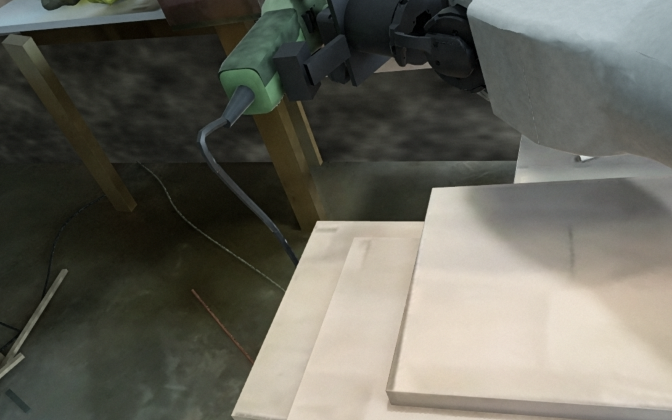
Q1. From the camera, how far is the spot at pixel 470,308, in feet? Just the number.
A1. 1.3

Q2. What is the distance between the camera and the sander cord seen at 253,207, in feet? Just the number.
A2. 1.7

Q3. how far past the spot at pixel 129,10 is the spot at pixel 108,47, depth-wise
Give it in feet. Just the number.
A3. 1.9

